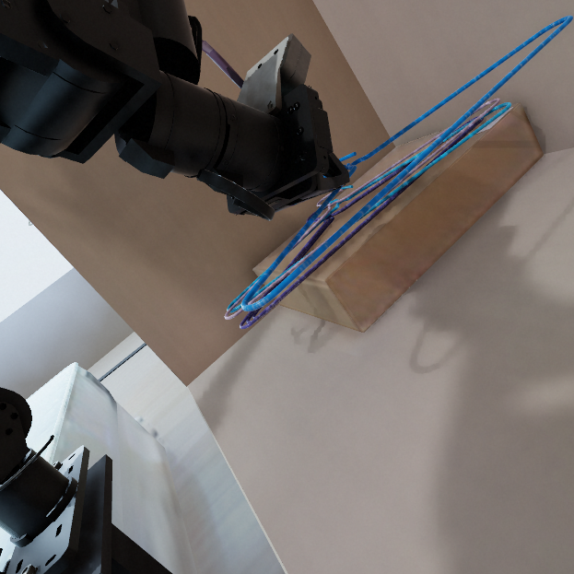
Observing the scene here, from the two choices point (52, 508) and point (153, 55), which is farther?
point (52, 508)

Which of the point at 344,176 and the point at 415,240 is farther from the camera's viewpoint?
the point at 415,240

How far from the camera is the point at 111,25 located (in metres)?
0.199

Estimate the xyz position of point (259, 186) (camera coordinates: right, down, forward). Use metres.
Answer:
(-0.020, -0.075, 0.312)

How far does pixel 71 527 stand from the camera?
36.1 cm

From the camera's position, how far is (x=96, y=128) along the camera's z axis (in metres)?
0.237

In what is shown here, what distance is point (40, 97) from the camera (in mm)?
191

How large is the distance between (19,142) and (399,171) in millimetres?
488

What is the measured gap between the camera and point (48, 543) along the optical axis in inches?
14.26

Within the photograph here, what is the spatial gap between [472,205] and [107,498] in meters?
0.534

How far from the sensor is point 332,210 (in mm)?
605

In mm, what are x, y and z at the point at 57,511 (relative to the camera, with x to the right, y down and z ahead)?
(-215, 211, 392)

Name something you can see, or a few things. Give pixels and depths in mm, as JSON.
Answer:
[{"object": "bright blue hanger", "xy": [493, 110], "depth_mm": 523}]

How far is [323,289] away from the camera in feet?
1.540

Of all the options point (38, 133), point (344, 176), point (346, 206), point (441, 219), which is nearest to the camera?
point (38, 133)

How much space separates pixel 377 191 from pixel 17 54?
0.494m

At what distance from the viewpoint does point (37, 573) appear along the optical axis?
0.332 meters

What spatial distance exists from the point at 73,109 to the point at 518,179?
0.526m
